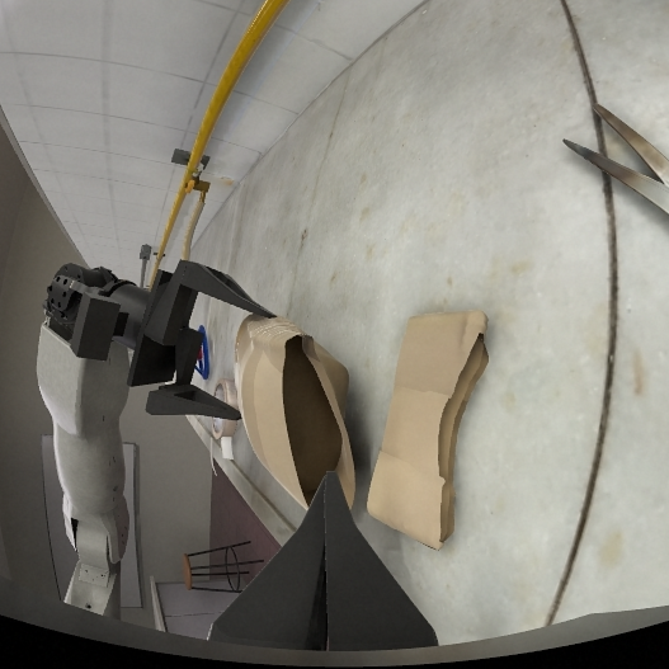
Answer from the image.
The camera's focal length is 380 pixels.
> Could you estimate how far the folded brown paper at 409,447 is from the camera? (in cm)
19.8 centimetres.
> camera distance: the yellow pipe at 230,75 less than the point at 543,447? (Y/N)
N.
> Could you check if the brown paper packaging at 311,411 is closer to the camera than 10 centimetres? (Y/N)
N.
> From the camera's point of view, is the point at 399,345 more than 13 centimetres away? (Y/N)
Y.
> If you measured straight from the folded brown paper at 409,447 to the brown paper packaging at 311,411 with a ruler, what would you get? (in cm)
7.6 centimetres.
